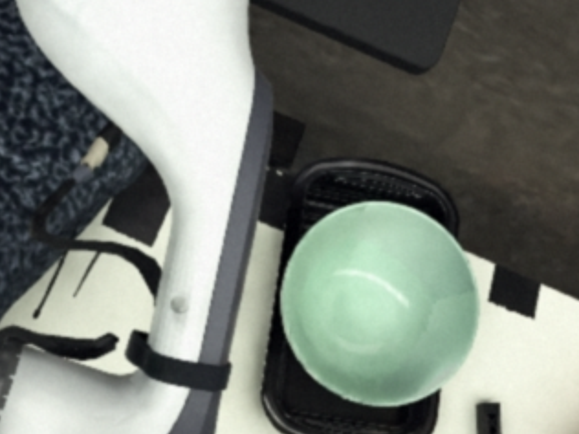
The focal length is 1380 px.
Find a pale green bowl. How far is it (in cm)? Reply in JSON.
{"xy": [372, 325], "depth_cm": 119.2}
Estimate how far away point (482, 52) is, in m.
2.142
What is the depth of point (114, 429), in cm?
63.4
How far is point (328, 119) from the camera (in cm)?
205.2
